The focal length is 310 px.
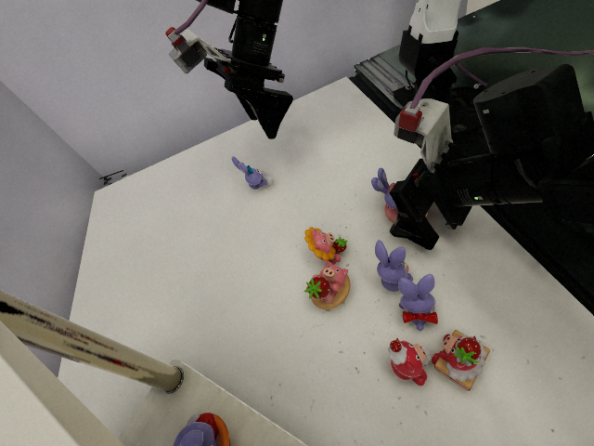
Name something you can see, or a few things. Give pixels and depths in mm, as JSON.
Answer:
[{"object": "pink animal toy", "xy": [316, 242], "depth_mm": 445}, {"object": "purple rabbit toy", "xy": [254, 175], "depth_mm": 591}]

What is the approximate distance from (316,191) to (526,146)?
342 millimetres

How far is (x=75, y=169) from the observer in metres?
0.76

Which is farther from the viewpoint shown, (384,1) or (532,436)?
(384,1)

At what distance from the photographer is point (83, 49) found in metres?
0.65

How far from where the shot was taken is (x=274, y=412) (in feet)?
1.23

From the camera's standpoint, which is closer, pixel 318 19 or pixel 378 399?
pixel 378 399

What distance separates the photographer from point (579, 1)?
2.315ft

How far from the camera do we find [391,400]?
34.9 centimetres

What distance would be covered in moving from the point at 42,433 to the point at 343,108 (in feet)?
2.40

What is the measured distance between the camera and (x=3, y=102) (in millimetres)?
629

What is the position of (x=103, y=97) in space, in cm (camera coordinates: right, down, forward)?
(-44.5, -28.9, 71.9)

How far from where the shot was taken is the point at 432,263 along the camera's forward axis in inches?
16.98

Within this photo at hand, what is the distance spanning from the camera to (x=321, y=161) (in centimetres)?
62.3

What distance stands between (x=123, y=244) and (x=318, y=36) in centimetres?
65.1

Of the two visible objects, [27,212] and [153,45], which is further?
[153,45]

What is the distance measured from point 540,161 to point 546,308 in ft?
0.60

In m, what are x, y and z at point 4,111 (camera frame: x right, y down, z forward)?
(-0.582, -0.220, 0.622)
